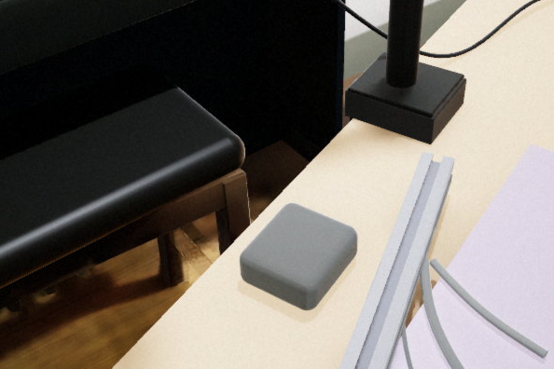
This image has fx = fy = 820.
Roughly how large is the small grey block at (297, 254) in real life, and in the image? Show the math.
Real span ≈ 7.2 cm
Opposite edges: (277, 298), (318, 212)
Span in pixels = √((318 − 277)² + (298 − 212)²) = 95 px
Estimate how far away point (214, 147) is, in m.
1.14
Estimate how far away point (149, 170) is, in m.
1.11
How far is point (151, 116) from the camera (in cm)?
120.7
